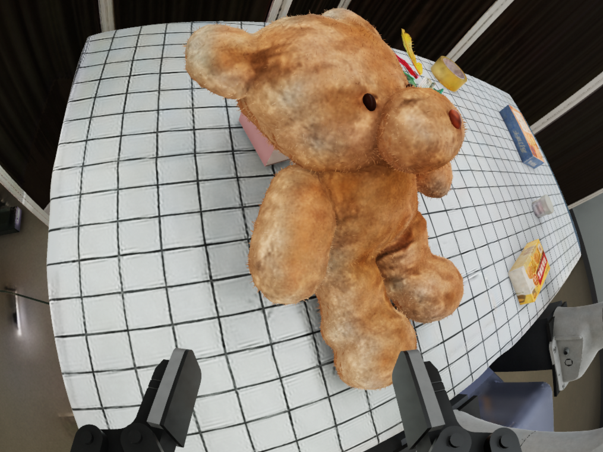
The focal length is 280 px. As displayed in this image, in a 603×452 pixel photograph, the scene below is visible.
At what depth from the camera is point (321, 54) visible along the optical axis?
0.517 ft

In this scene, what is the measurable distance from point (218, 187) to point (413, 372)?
0.281 m

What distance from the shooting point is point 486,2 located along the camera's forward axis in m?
0.731

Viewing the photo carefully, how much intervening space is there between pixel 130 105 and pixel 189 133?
100 millimetres

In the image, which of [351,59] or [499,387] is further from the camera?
[499,387]

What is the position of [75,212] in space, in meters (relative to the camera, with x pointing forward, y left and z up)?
(0.246, 0.250, 0.015)

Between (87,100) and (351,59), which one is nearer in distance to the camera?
(351,59)

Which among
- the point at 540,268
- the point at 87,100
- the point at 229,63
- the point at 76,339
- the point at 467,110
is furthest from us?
the point at 467,110

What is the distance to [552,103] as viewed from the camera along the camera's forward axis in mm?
940

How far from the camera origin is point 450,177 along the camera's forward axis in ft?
0.929

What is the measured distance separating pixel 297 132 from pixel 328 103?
2.9cm

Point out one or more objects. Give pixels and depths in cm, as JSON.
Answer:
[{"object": "teddy bear", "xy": [356, 208], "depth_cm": 21.7}, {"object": "yellow tape roll", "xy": [449, 77], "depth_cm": 59.2}, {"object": "yellow snack box", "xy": [533, 255], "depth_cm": 45.4}]

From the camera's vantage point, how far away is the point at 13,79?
1.187 feet

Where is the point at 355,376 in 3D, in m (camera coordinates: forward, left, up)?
(0.237, -0.051, -0.141)

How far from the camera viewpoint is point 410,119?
0.519 ft

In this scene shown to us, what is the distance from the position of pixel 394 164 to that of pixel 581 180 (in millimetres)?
1728

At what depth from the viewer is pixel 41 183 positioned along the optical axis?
656 mm

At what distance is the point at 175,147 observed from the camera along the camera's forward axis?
0.314 m
